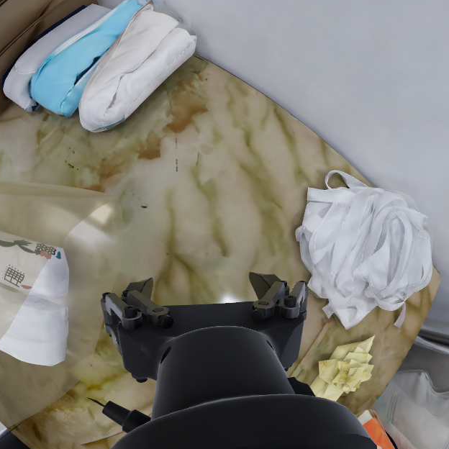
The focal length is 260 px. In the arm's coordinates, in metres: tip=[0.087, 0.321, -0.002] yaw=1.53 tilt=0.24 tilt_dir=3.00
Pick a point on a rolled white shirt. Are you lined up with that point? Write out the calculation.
Rolled white shirt: pixel (155, 44)
Where the gripper would land: (196, 272)
Gap right in the image ≈ -0.043 m
Gap up in the image ≈ 0.318 m
Image right, in the arm's axes = (cos(yaw), sin(yaw)) = (cos(1.53), sin(1.53)) = (0.041, 0.999)
Image up, in the arm's axes = (-sin(yaw), cos(yaw)) = (-0.999, 0.041)
Move = gap right × image right + gap up × image up = -0.043 × (0.041, 0.999) + 0.318 × (-0.999, 0.041) = (-0.319, -0.030) m
Target = tip + move = (0.087, 0.321) + (-0.319, -0.030) = (-0.232, 0.291) m
Distance to move = √((-0.319)² + (-0.030)²) = 0.320 m
Lined up (within 0.02 m)? 0.320 ≥ 0.02, so no
